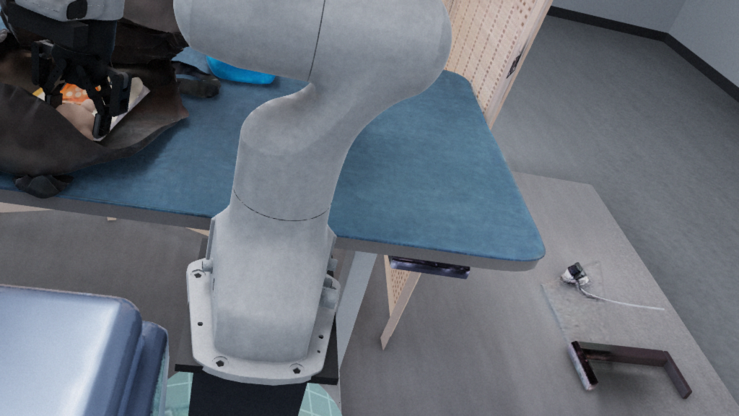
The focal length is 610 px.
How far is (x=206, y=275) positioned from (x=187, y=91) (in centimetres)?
47.5

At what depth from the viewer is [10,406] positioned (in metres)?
0.526

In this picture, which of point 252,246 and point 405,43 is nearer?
point 405,43

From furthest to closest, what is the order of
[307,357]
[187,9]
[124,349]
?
[307,357] → [124,349] → [187,9]

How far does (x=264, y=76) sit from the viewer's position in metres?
1.183

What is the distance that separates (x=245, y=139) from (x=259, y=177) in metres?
0.041

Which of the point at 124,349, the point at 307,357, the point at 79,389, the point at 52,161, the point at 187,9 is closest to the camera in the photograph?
the point at 187,9

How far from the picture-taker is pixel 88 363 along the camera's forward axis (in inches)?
22.72

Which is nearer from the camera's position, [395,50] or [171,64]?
[395,50]

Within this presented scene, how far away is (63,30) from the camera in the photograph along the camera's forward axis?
0.717m

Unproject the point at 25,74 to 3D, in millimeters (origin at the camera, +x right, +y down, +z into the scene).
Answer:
(-569, -221, 1015)

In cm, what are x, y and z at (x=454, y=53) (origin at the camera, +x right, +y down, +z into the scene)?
(22.4, -40.8, 161.9)

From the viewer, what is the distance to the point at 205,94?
3.597 feet

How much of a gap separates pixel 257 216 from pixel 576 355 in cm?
149.7

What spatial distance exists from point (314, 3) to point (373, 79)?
0.083 meters

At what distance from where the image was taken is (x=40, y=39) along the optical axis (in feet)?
3.375

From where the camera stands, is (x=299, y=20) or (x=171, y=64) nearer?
(x=299, y=20)

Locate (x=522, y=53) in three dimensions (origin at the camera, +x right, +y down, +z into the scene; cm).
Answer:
(30.7, -31.0, 123.5)

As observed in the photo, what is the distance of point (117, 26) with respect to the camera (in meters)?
0.946

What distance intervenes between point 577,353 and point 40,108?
63.11 inches

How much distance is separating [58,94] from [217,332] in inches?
17.80

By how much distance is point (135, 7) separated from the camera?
914mm

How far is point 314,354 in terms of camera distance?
0.675 m
